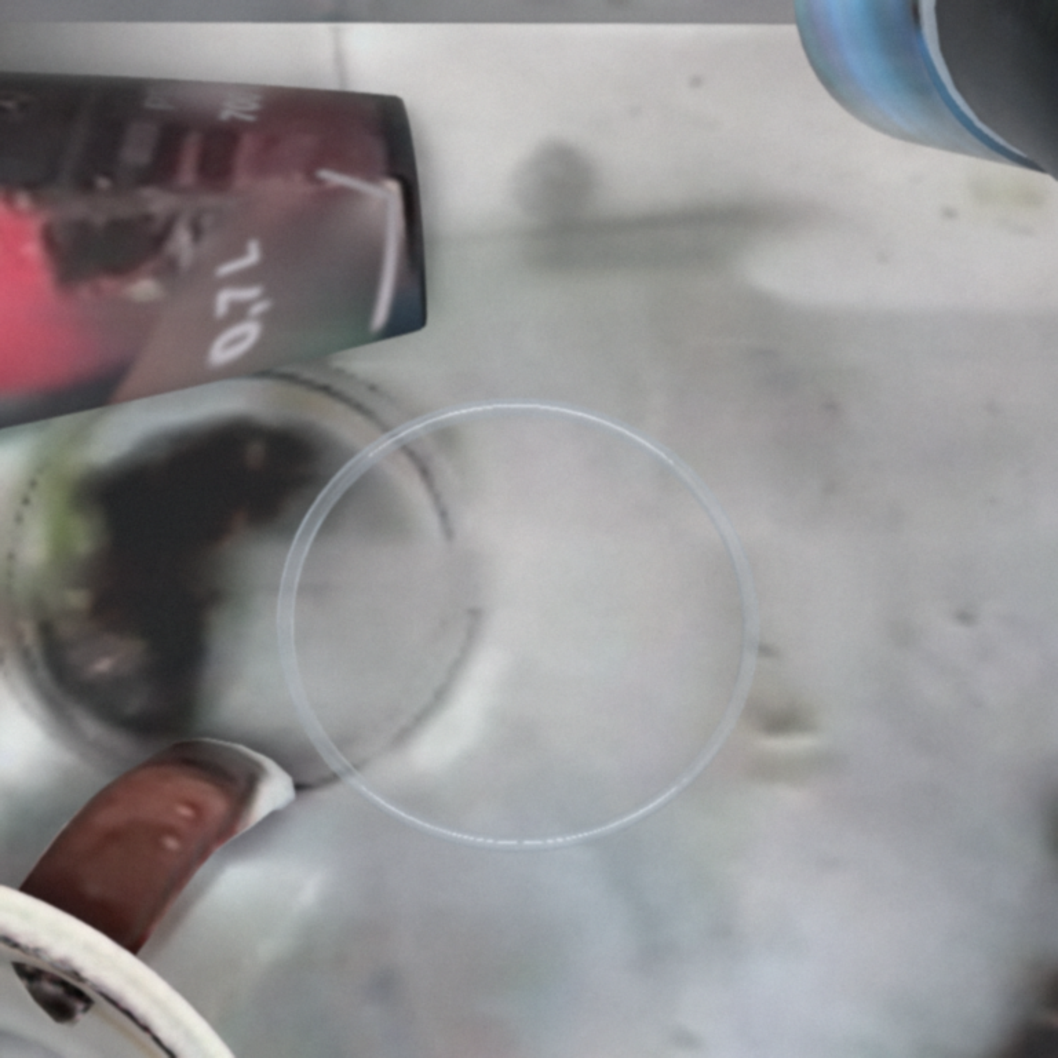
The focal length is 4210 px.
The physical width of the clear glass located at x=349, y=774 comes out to 8.0 cm.
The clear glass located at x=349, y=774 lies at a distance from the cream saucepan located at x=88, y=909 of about 7.3 cm.
